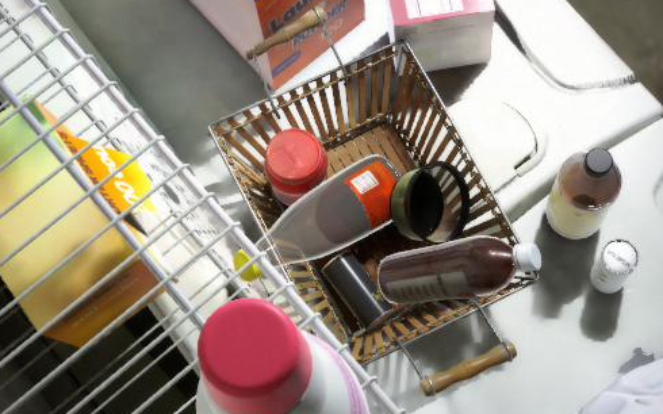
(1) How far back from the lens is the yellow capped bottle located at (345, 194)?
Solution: 1.33 meters
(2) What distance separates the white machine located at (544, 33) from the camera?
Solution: 1.54 meters
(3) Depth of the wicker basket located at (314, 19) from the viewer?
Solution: 1.34 meters
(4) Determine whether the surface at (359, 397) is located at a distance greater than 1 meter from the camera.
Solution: no
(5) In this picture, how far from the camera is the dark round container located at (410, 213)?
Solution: 1.32 meters
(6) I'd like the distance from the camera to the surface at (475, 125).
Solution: 1.45 meters
